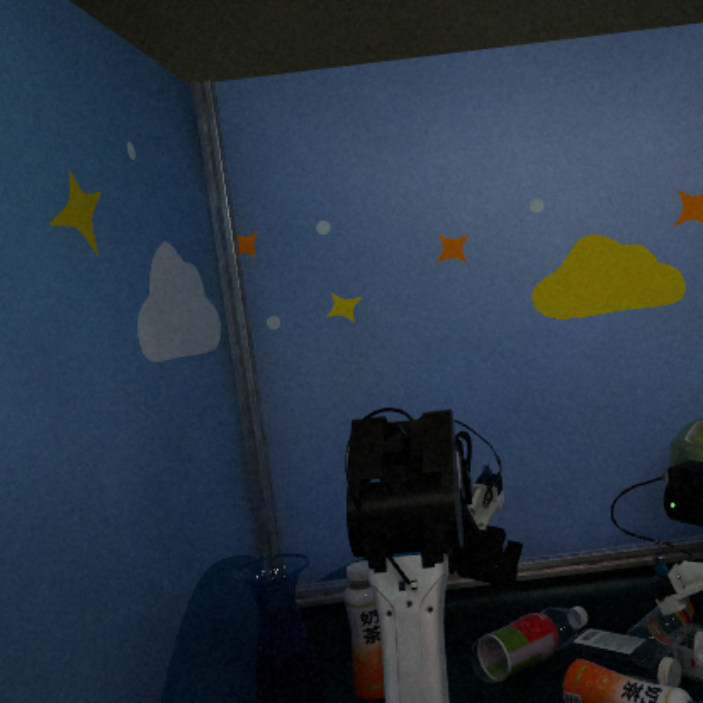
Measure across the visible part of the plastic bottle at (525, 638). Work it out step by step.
Real span: about 6.4 cm
Edge pixels: (516, 620), (537, 663)
Span in pixels = sqrt((537 - 516)^2 + (663 - 620)^2) = 48 px
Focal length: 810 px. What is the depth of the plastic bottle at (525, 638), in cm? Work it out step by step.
Depth = focal length * real span / span in pixels = 810 * 6.4 / 48 = 108.0 cm
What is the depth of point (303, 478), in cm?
135.9
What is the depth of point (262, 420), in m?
1.345
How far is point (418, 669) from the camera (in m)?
0.627
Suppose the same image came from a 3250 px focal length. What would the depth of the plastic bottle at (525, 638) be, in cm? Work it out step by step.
Depth = focal length * real span / span in pixels = 3250 * 6.4 / 48 = 433.3 cm
